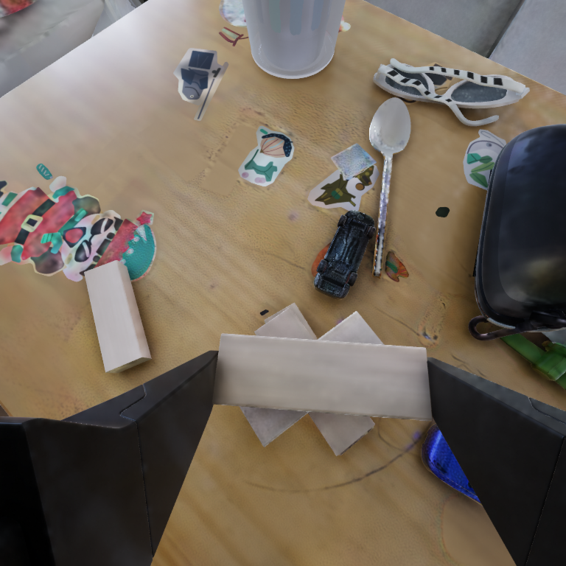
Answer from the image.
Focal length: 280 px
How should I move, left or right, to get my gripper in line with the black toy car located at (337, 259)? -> right
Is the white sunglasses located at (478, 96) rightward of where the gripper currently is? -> yes
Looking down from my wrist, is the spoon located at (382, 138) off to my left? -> no
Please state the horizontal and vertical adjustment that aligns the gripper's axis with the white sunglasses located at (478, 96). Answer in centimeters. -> right 16.2 centimeters and up 16.1 centimeters
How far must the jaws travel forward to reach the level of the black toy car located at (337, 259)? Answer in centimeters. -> 9.9 centimeters
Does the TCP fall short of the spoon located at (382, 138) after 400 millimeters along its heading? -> no
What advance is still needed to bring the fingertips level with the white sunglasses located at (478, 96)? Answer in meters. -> 0.197 meters
